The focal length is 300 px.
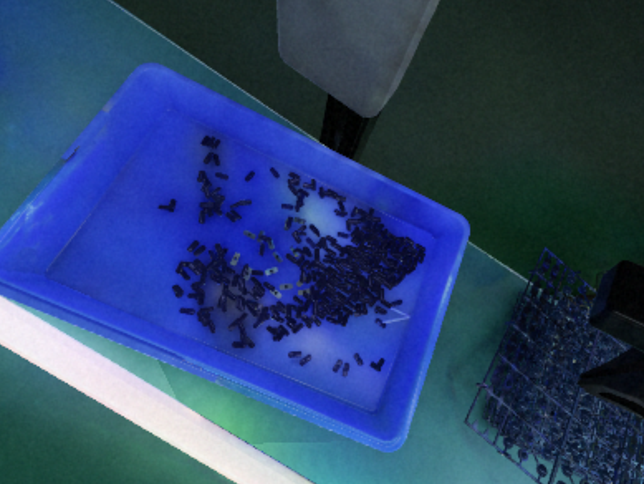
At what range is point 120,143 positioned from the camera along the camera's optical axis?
39.9 cm

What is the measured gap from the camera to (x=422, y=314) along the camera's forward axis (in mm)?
381

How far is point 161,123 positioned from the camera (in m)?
0.438

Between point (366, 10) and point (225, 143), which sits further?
point (225, 143)

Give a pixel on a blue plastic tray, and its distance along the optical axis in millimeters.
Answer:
(101, 237), 392 millimeters

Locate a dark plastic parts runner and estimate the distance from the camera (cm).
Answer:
[542,405], 23.3 cm

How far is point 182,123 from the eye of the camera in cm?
44.1

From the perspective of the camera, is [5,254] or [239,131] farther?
[239,131]

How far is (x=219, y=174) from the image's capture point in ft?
1.394

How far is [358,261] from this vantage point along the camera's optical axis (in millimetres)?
414

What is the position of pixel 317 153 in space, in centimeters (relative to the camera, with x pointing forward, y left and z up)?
(39.7, 0.3, 11.3)

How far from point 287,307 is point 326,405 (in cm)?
12.2

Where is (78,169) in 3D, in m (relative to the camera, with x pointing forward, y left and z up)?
(0.366, 0.265, 0.078)

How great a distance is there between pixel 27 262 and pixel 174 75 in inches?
10.35

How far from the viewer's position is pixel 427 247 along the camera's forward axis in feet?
1.426

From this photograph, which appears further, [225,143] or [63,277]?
[225,143]

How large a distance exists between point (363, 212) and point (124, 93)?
31.7 centimetres

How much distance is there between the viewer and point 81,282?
1.239 ft

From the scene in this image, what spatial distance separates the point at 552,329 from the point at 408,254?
19.8cm
